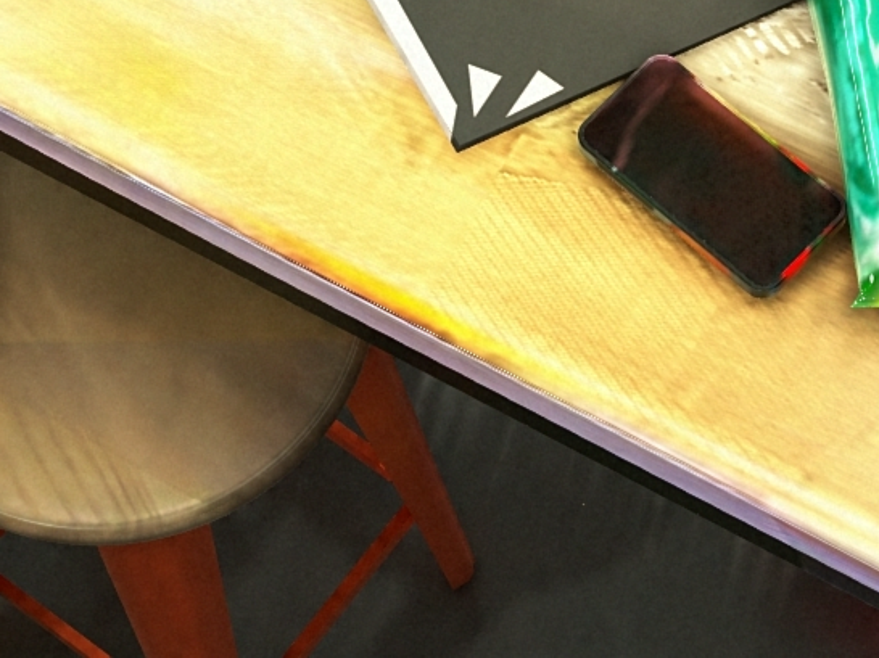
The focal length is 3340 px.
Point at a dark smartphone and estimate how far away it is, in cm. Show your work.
Location: (673, 135)
Opposite edges: (613, 93), (811, 257)
Size in the image = sqrt((811 - 613)^2 + (257 - 93)^2) = 257 px
Real size: about 13.9 cm
Depth = focal length * real size / size in the image = 3340 * 13.9 / 257 = 180.6 cm
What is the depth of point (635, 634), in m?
2.647
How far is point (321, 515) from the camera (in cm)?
269.6
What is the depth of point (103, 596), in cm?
267.2
